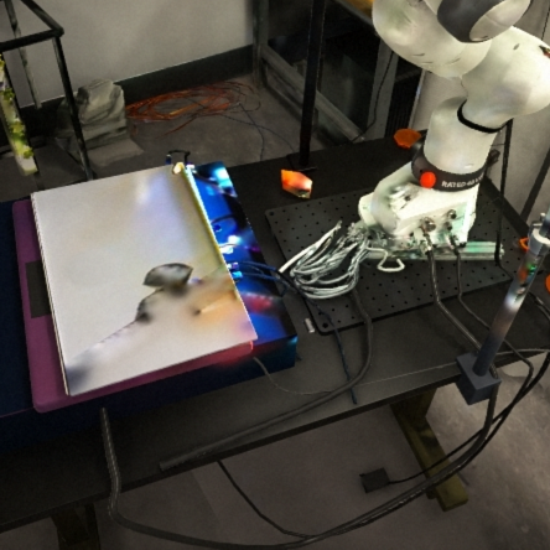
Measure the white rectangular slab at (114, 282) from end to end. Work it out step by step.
Real size ~ 29.6 cm
Edge pixels: (22, 306), (222, 256)
Size in the image = sqrt((222 - 22)**2 + (306 - 256)**2) = 206 px
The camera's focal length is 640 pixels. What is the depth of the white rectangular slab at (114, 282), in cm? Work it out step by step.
Depth = focal length * real size / size in the image = 640 * 29.6 / 206 = 92.0 cm
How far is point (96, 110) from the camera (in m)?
2.502
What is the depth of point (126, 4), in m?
2.530
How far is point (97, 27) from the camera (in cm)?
252.2
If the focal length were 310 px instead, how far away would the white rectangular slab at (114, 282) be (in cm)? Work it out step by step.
Depth = focal length * real size / size in the image = 310 * 29.6 / 206 = 44.5 cm
